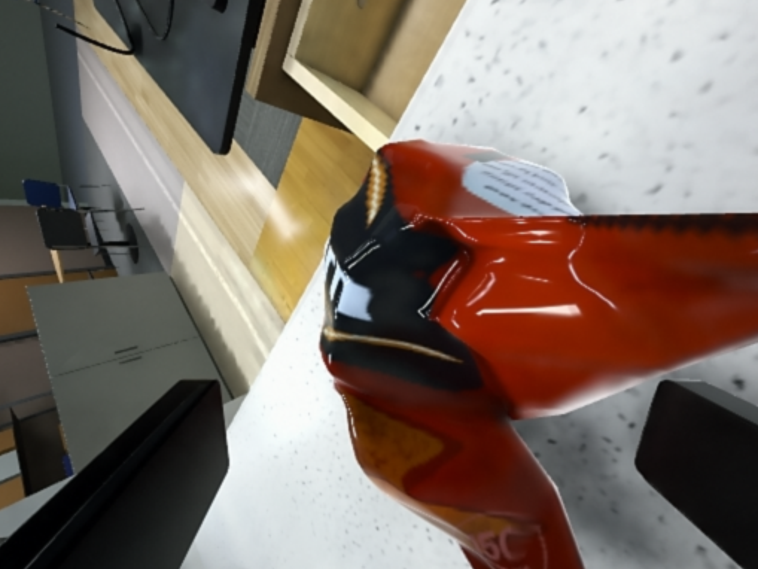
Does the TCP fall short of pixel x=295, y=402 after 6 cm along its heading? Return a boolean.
true
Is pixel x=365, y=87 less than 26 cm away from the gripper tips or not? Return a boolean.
false
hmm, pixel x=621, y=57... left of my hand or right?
right
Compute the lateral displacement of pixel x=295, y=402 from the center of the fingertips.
left: 60 mm
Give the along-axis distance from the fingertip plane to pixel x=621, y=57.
~29 mm
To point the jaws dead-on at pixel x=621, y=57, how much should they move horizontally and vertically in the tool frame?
right: 56 mm, up: 81 mm
